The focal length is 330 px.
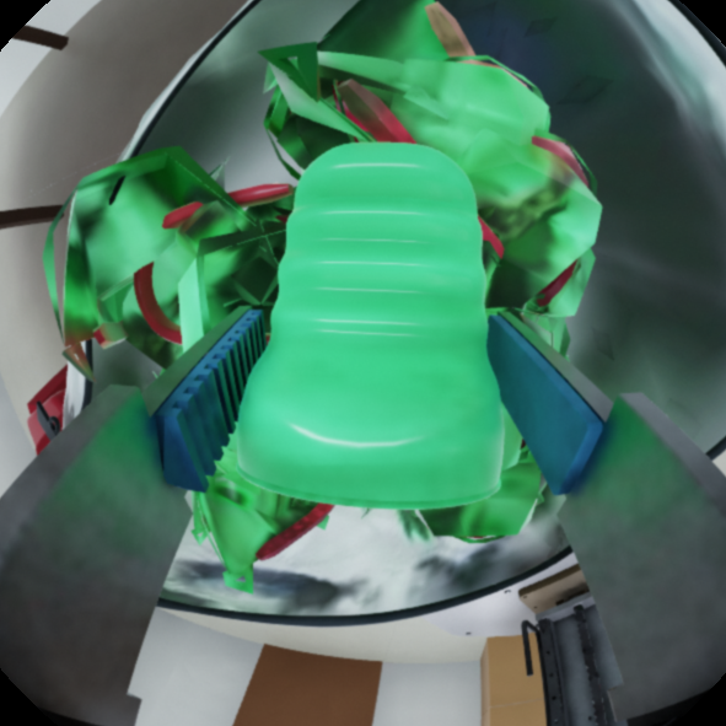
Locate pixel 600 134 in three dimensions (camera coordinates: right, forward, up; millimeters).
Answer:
(110, 98, 106)

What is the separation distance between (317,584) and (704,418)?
255 mm

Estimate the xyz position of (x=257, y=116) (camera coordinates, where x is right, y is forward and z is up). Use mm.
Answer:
(-80, 190, 185)

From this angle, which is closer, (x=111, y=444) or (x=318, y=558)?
(x=111, y=444)

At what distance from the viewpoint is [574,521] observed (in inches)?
1.70

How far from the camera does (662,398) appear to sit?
0.12 meters

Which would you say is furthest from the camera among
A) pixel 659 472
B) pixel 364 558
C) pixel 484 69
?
pixel 364 558

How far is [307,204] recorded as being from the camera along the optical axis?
0.266 feet

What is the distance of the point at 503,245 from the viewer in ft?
0.34

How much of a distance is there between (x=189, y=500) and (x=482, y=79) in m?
0.36

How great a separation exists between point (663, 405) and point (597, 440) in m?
0.14

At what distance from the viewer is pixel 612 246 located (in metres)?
0.15

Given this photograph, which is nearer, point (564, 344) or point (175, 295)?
point (175, 295)

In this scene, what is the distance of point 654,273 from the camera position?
0.397 feet

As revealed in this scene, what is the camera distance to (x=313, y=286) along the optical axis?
8.1 centimetres

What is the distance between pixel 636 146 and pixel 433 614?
0.67 meters

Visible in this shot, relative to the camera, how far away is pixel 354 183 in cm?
7.5
